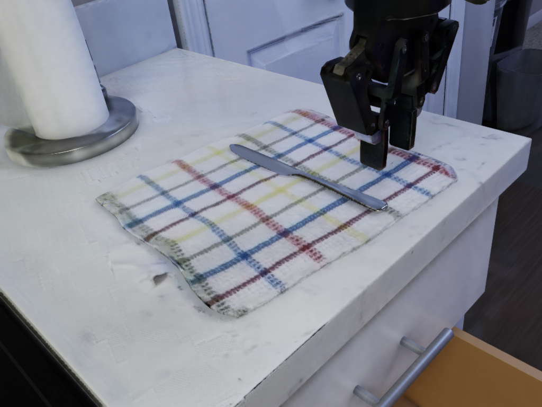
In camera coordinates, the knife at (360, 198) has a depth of 50.5 cm.
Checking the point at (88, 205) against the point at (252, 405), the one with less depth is the point at (252, 405).
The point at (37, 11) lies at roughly 58.6 cm from the camera.
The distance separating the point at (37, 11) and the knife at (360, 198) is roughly 40.0 cm.
